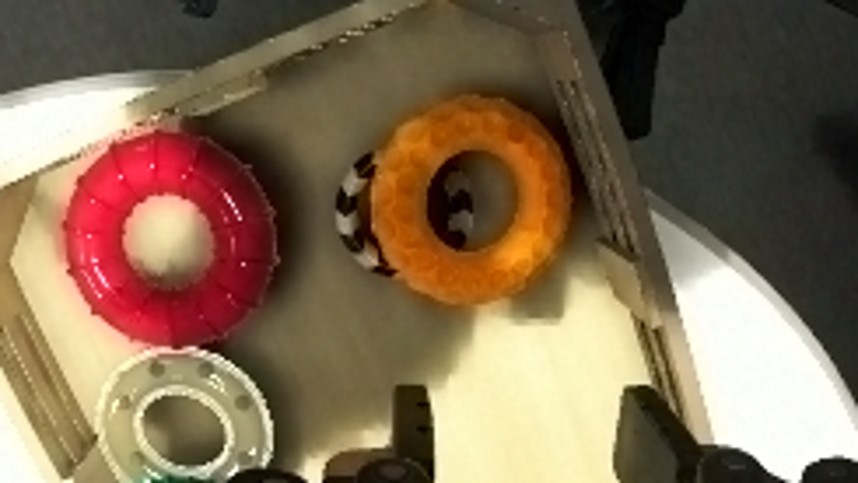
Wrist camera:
* **width (the yellow-orange ring at (404, 173)) (centimeters):** 8
